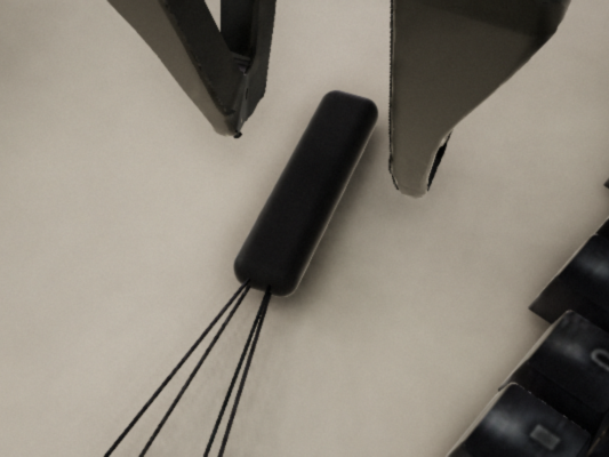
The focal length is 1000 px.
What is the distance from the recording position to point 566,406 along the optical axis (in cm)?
17.0

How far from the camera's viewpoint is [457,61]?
127 mm

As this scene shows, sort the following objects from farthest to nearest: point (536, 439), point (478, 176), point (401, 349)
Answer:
point (478, 176), point (401, 349), point (536, 439)

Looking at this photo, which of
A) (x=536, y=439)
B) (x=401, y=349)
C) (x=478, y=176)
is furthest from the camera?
(x=478, y=176)

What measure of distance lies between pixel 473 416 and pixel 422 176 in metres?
0.044

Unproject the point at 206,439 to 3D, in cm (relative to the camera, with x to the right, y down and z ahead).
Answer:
(-1.7, 3.7, 17.6)

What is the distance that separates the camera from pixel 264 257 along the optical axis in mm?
186

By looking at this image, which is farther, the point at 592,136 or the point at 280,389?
the point at 592,136

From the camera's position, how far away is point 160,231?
7.98 inches

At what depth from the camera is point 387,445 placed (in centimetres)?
17.5

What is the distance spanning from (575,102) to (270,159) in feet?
0.226

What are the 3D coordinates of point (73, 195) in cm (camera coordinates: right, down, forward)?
(-4.8, -0.7, 20.8)

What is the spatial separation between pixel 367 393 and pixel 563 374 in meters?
0.035

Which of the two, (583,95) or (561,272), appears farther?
(583,95)

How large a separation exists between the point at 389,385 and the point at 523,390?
2.5 cm

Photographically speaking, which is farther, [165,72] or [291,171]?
[165,72]

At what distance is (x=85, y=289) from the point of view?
195 mm

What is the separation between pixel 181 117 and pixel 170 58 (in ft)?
0.184

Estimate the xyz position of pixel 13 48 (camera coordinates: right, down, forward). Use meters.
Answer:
(-0.068, -0.042, 0.234)

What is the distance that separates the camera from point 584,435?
164mm

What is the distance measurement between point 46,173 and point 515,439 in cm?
11.1

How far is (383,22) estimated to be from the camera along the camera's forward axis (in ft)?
0.781

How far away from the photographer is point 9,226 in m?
0.204
